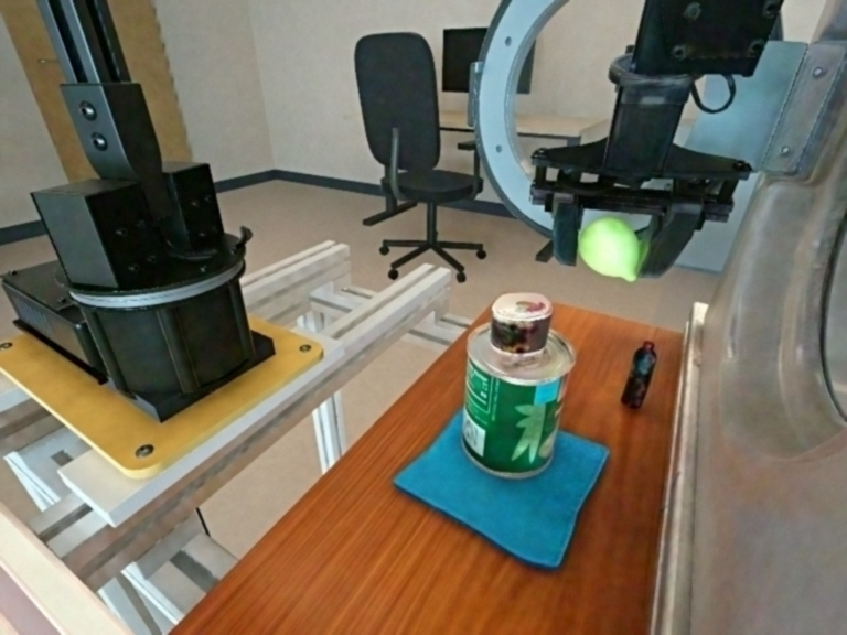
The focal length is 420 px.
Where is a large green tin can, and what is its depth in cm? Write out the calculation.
Position in the image: (521, 413)
Opposite edges: (465, 396), (562, 407)
Span in the image = √((562 − 465)² + (407 − 396)²) = 98 px
Actual span ≈ 6.1 cm
Depth = focal length × actual span ÷ span in the image = 420 × 6.1 ÷ 98 = 26.1 cm
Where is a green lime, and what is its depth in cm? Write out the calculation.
Position in the image: (606, 249)
Opposite edges: (605, 274), (612, 217)
Span in the image = √((612 − 605)² + (274 − 217)²) = 57 px
Actual span ≈ 3.5 cm
Depth = focal length × actual span ÷ span in the image = 420 × 3.5 ÷ 57 = 25.8 cm
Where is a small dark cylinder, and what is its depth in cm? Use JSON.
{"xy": [647, 367], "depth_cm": 32.8}
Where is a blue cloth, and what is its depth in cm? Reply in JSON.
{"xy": [550, 507], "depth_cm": 26.3}
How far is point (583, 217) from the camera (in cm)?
39.0
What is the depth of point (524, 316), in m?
0.241
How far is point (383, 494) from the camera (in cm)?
27.8
